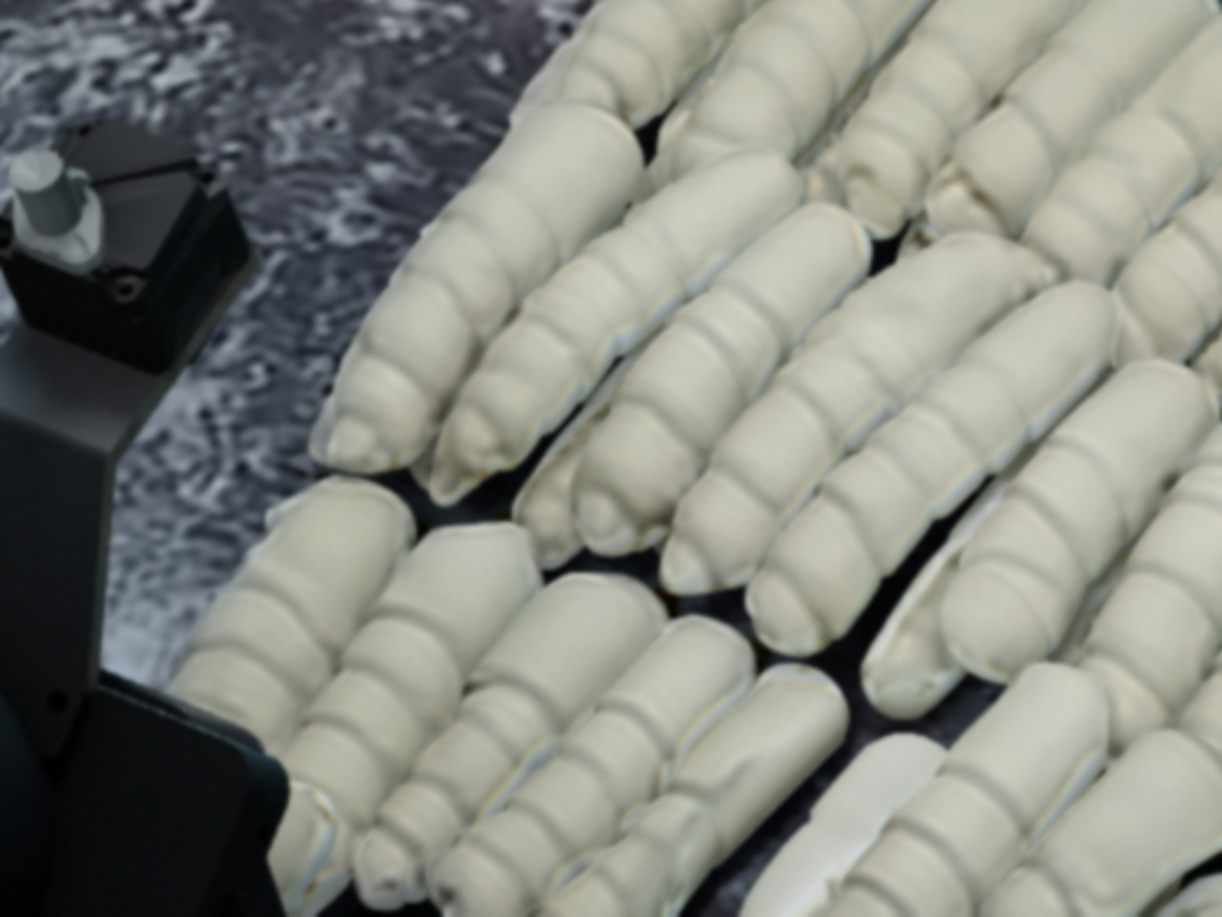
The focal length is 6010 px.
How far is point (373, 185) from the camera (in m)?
1.174
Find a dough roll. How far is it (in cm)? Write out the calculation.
Pixel: (801, 50)
Edge pixels: (766, 3), (856, 82)
Apparent span = √((856 - 766)² + (82 - 3)²) = 120 px
Physical span ≈ 2.3 cm
Distance from the camera = focal length × physical span / apparent span = 6010 × 2.3 / 120 = 115.2 cm
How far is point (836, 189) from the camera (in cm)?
114.9
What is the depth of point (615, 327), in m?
1.099
